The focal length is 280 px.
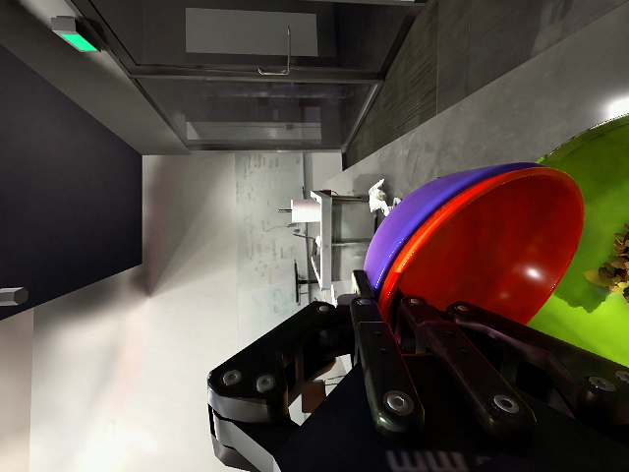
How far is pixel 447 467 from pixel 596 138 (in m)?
0.22

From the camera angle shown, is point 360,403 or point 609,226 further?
point 609,226

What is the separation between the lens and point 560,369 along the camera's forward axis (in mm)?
84

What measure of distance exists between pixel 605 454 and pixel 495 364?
51 millimetres

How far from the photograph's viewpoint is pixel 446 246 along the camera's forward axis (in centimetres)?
19.3

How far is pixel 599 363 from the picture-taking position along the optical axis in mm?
85

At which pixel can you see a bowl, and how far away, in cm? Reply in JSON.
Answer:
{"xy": [383, 258], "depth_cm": 13.6}

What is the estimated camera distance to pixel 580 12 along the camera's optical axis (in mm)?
1084

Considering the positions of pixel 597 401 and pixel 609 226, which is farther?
pixel 609 226

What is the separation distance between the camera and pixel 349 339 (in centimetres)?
11.8

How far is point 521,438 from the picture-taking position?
6.1 centimetres

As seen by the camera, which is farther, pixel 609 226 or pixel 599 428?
pixel 609 226

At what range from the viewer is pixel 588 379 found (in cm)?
8.0

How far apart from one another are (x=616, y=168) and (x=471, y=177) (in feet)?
0.52

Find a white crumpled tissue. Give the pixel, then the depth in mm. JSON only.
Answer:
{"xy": [377, 188], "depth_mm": 730}

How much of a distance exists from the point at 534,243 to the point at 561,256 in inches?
0.63

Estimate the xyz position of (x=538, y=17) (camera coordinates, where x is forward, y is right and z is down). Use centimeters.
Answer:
(126.1, 102.2, -99.9)

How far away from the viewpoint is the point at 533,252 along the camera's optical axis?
18.9 cm

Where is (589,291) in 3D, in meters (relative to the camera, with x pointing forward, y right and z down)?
(0.226, 0.225, 0.045)
